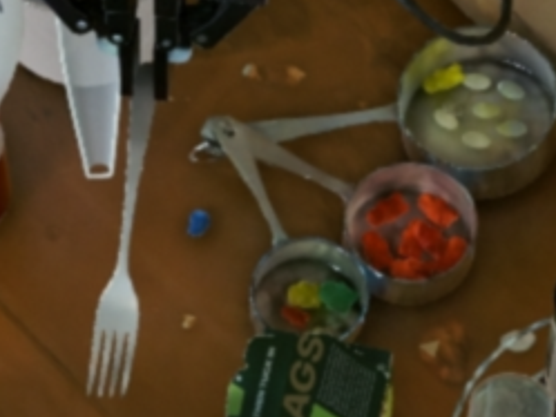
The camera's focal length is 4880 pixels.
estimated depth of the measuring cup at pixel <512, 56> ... 2.66 meters
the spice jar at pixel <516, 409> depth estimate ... 2.38 meters
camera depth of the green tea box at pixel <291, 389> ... 2.46 meters
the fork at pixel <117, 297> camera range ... 2.45 meters
